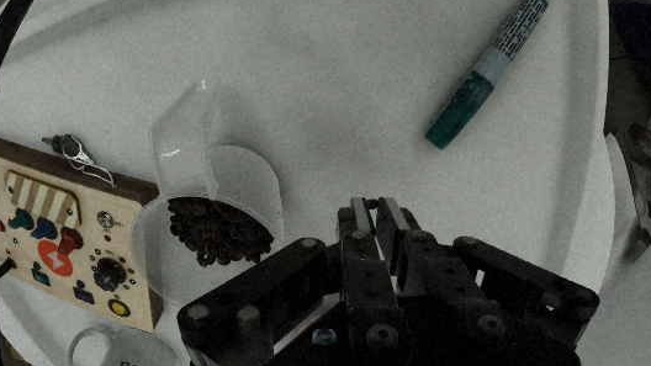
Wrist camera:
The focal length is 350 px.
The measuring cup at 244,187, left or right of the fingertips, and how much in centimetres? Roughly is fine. Left 6 centimeters.
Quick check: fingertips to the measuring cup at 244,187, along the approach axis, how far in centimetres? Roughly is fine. 1 centimeter.
